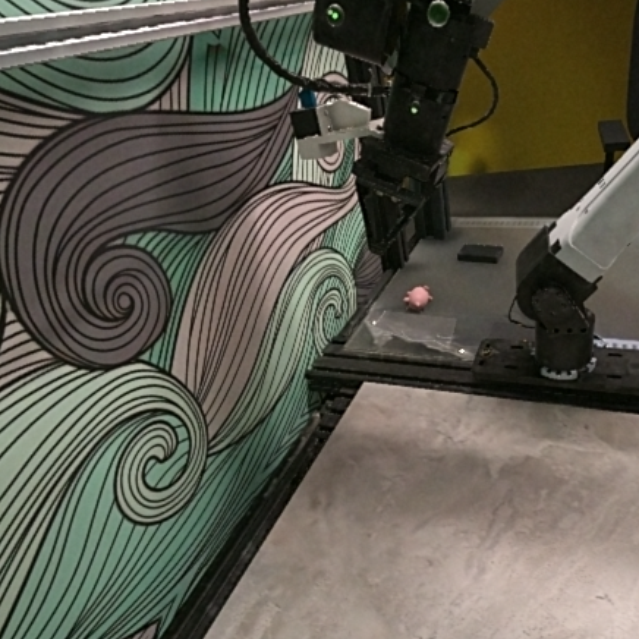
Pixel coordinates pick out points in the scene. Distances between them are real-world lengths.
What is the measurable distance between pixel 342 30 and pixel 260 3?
5.64 inches

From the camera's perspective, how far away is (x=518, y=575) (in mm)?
391

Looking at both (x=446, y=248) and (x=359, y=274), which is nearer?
(x=359, y=274)

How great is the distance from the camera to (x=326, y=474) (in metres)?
0.538

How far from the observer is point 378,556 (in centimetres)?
44.1

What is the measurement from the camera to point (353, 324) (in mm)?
777

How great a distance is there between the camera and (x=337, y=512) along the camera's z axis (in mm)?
493

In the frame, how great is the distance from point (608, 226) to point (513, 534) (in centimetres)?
28.6

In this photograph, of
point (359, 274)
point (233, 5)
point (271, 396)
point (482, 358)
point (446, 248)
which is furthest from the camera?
point (446, 248)

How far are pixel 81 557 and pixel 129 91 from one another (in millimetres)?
361

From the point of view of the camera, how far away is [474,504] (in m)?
0.458

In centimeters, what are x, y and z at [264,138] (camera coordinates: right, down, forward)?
(-5.4, -19.4, 60.7)

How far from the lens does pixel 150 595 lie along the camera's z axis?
48.8cm

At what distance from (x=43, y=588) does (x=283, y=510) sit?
202mm

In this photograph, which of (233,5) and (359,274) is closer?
(233,5)

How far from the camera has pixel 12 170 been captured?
0.382 meters

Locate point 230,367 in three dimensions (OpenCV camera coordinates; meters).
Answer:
(-0.088, 0.052, 0.574)

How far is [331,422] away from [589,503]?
29.9cm

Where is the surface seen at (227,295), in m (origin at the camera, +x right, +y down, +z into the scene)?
(-0.088, -0.022, 0.566)

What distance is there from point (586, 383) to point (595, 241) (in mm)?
158

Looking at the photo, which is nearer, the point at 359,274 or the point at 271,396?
the point at 271,396

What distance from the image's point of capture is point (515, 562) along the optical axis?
0.401 meters

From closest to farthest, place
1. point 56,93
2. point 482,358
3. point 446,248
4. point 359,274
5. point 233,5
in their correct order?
1. point 56,93
2. point 233,5
3. point 482,358
4. point 359,274
5. point 446,248
